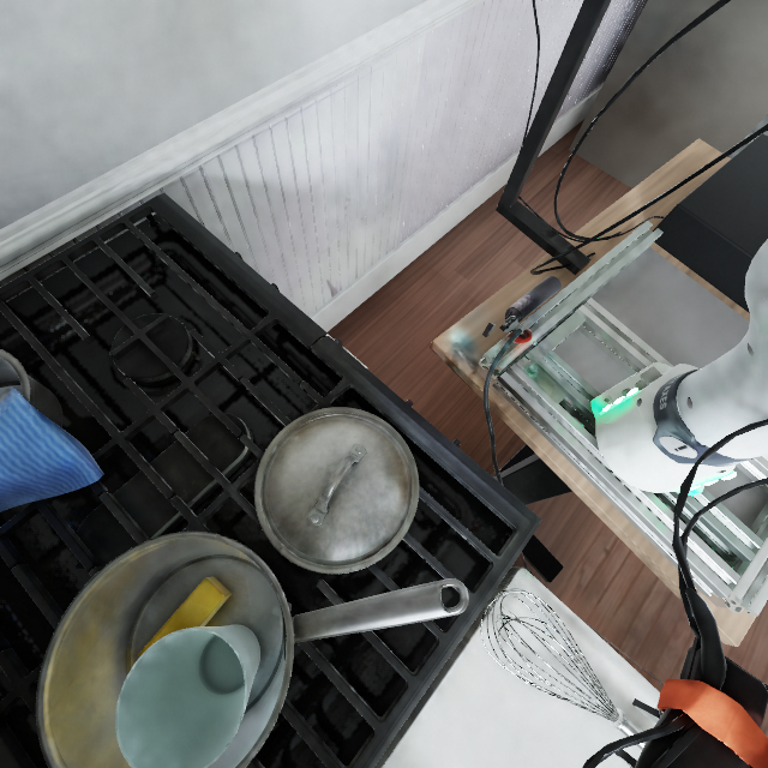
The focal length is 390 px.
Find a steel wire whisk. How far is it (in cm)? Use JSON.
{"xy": [625, 724], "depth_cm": 40.9}
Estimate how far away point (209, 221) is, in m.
0.859
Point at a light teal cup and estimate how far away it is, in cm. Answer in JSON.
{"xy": [208, 695], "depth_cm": 37.0}
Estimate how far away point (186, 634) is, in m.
0.323
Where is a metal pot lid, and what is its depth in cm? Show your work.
Pixel: (342, 503)
Opposite edges: (336, 407), (336, 573)
Size in the image = 573 - 407 = 166 px
Real size ≈ 19.3 cm
Depth = focal length · real size / size in the image = 390 · 19.3 / 166 = 45.3 cm
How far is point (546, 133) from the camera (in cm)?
71.6
